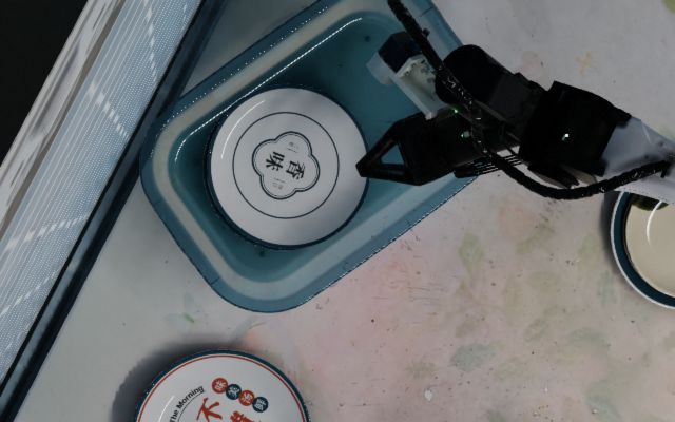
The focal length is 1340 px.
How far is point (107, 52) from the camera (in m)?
0.69
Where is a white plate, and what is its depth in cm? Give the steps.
Position in the image: (277, 142)
Endpoints: (288, 84), (288, 248)
Apparent size = 248 − 84 = 164 px
Physical size ≈ 18.0 cm
Distance = focal length × physical size / apparent size = 1340 × 18.0 / 164 = 147.1 cm
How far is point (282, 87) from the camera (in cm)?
146.1
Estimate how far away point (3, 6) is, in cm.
219.7
